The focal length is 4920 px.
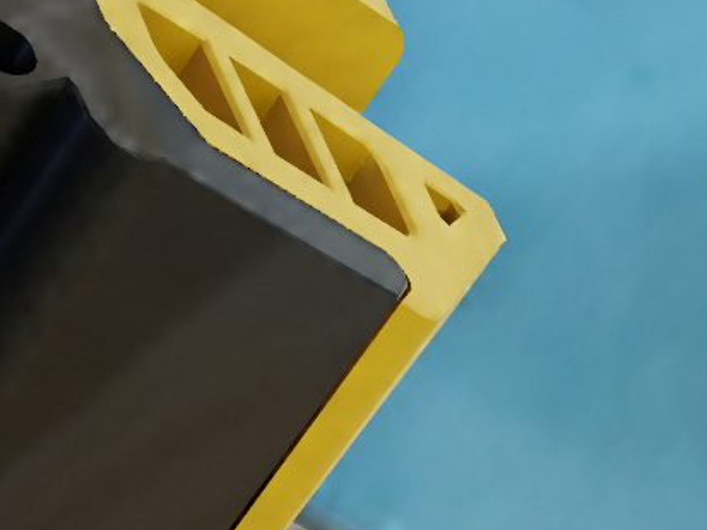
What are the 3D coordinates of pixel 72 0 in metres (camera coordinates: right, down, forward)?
(-0.020, -0.019, 0.360)

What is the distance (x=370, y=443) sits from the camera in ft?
1.436

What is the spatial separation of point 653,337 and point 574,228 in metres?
0.015

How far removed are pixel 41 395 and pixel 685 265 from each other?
0.323ft

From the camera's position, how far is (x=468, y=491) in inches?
17.08

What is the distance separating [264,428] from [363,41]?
5.3 cm

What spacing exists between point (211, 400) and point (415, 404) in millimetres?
67

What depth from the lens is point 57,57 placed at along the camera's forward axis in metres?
0.353

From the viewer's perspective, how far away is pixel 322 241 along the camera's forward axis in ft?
1.207

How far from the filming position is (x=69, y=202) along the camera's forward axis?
353mm

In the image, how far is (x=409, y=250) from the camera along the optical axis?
0.384 metres

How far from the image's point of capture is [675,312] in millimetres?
445

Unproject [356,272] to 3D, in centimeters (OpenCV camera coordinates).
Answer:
(0.0, 0.1, 37.0)

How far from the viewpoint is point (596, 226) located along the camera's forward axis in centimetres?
45.2

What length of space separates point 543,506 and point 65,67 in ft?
0.310

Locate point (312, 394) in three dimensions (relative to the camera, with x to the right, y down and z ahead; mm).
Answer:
(-3, 10, 380)

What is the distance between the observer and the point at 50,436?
1.215 feet
